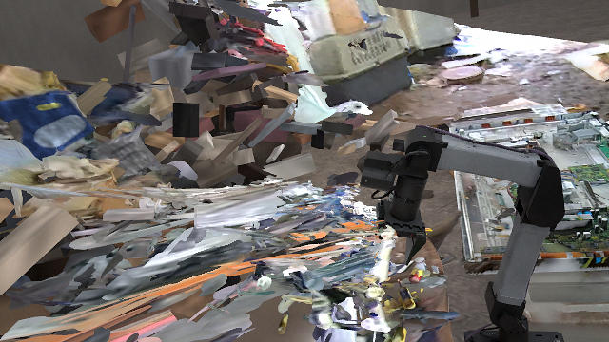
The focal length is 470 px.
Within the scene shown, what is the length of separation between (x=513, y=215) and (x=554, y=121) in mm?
776

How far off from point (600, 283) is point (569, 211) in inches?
10.21

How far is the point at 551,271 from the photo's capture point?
122.7 cm

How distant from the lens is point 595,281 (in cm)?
116.5

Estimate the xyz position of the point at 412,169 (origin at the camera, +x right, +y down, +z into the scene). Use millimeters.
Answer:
(201, -3, 870)

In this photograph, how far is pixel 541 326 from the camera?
1102mm

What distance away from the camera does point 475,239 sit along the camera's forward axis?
1397 mm

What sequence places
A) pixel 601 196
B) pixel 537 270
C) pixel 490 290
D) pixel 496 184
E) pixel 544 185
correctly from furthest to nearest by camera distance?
1. pixel 496 184
2. pixel 601 196
3. pixel 537 270
4. pixel 490 290
5. pixel 544 185

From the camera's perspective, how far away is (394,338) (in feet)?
2.84

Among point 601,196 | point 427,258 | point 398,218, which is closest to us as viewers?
point 398,218

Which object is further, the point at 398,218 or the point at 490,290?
the point at 490,290

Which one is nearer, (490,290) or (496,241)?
(490,290)

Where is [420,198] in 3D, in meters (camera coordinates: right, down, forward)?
(0.228, 0.053, 0.921)

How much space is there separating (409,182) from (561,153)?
116.5 centimetres

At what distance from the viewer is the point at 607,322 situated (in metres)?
1.06

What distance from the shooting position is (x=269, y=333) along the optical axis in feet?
3.21

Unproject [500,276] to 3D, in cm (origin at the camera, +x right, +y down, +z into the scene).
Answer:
(40.8, 22.0, 96.9)

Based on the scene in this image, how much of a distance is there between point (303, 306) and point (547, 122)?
59.46 inches

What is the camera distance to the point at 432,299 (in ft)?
3.18

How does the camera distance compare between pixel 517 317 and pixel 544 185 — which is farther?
pixel 517 317

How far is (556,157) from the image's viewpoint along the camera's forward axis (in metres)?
1.75

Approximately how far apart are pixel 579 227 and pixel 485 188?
37.4 cm

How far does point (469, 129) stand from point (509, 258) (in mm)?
1267
